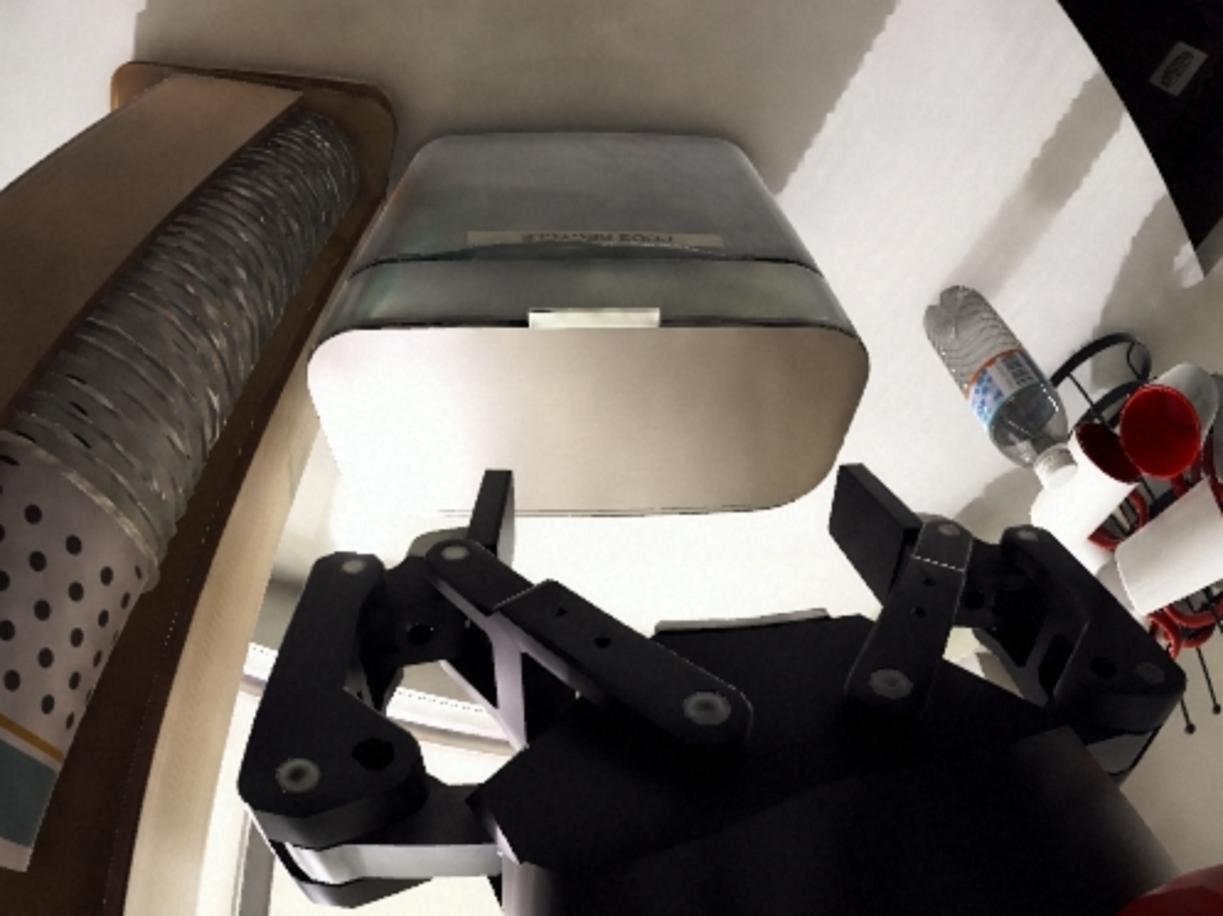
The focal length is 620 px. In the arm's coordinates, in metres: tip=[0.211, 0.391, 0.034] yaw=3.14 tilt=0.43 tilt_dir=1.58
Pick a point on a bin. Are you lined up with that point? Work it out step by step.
Bin: pixel (638, 286)
Where the gripper would land: (647, 327)
Gap right in the image: about -0.001 m
Gap up in the image: about 0.000 m
Image right, in the arm's axes = (cos(yaw), sin(yaw)) = (cos(3.14), sin(3.14)) = (-1.000, 0.002)
Image up, in the arm's axes = (-sin(yaw), cos(yaw)) = (-0.002, -1.000)
Move = gap right * image right + gap up * image up = -0.001 * (-1.000, 0.002) + 0.000 * (-0.002, -1.000) = (0.001, 0.000) m
New position = tip + move = (0.211, 0.391) + (0.001, 0.000) = (0.212, 0.391) m
Distance to move = sqrt(0.001^2 + 0.000^2) = 0.001 m
Lined up (within 0.02 m)? 0.001 < 0.02, so yes
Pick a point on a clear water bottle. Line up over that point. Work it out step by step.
Clear water bottle: pixel (985, 341)
Where the gripper would land: (647, 327)
Gap right in the image: about 0.297 m
Gap up in the image: about -0.114 m
Image right, in the arm's axes = (cos(yaw), sin(yaw)) = (cos(3.14), sin(3.14)) = (-1.000, 0.002)
Image up, in the arm's axes = (-sin(yaw), cos(yaw)) = (-0.002, -1.000)
Move = gap right * image right + gap up * image up = 0.297 * (-1.000, 0.002) + (-0.114) * (-0.002, -1.000) = (-0.297, 0.115) m
New position = tip + move = (0.211, 0.391) + (-0.297, 0.115) = (-0.086, 0.506) m
Distance to move = sqrt((-0.297)^2 + 0.115^2) = 0.318 m
Lined up before moving (within 0.02 m)? 0.318 >= 0.02, so no
